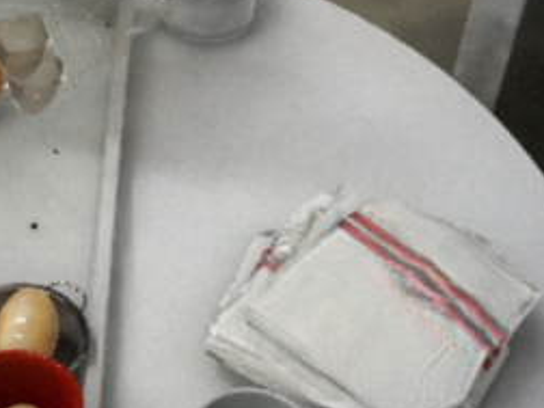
**What's the as-the-crow-flies distance from the steel pot located at (229, 14) to the towel located at (355, 277)?
A. 373 mm B. 588 mm**
A. 373 mm

**In terms of distance to the camera, which is greater: the towel located at (355, 277) or the steel pot located at (229, 14)?
A. the steel pot B. the towel**
A. the steel pot

**Where along the depth axis is the spot at (150, 344), counting from the camera?
A. 2280 mm B. 1111 mm**
B. 1111 mm

**If you stretched a string from the spot at (275, 24) straight to the spot at (46, 296), how long would it be?
A. 92 mm B. 201 mm C. 442 mm D. 42 mm**
C. 442 mm

